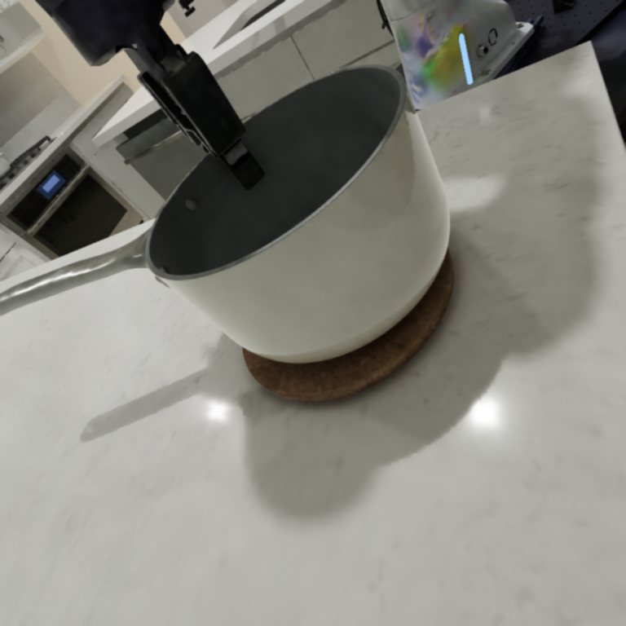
Input: distance camera the white pot at (342, 246)
A rough figure will do.
Output: About 21 cm
Input: distance camera the spot at (223, 501)
A rough figure will do.
Output: About 28 cm
Input: distance camera the spot at (120, 270)
A rough figure will do.
Output: About 33 cm
